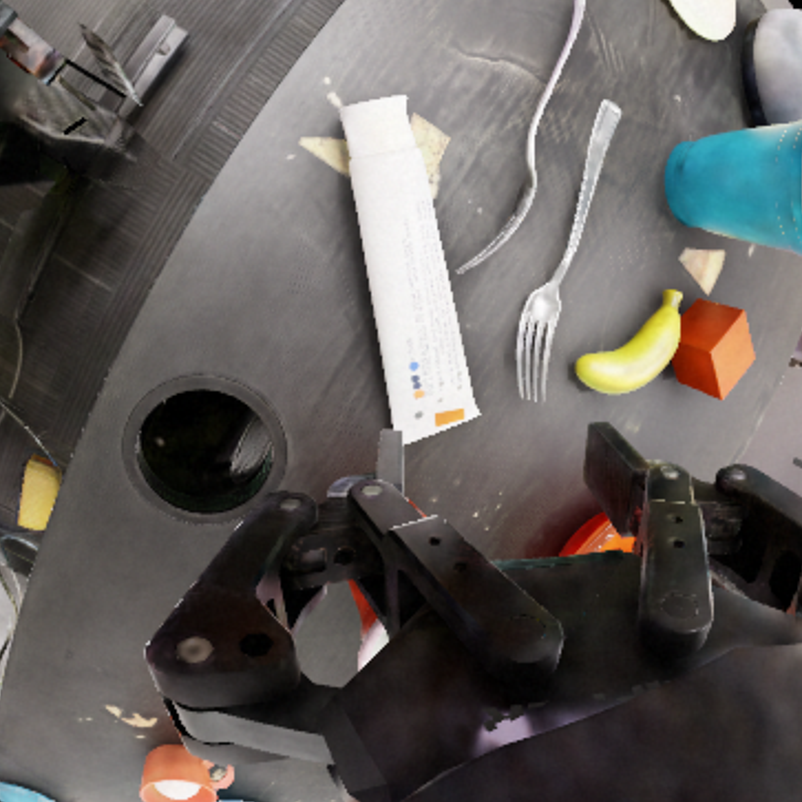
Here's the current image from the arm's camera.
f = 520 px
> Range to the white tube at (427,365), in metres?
around 0.258 m
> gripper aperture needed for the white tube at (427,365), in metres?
around 0.038 m
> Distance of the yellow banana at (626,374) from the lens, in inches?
around 11.6 in
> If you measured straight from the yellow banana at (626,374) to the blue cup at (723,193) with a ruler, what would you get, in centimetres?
around 12.6 cm
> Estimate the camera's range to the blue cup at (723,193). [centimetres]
around 25.8 cm
